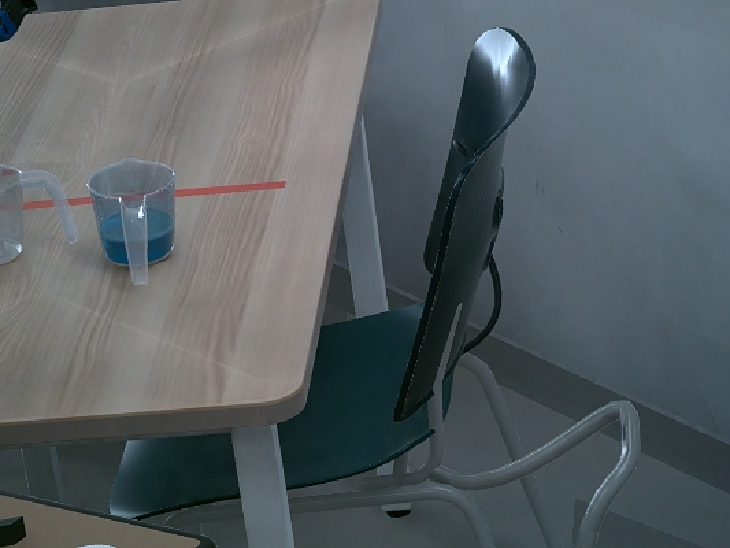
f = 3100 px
Give me the difference in range between the spot at 618,218 and the clear beaker at pixel 134,192, the first being farther. Answer: about 0.90 m
does the spot at 686,69 exceed 2.8 m in distance from the camera
(Y/N) Answer: Y
Distance between the spot at 129,484 and the clear beaker at pixel 134,192 please Answer: about 0.43 m
How far from the camera would you say the spot at 377,278 is? Answer: about 4.07 m
In this picture, how far from the camera is the spot at 200,344? Answer: about 3.04 m
From the camera, how far is the spot at 497,144? Answer: about 3.31 m
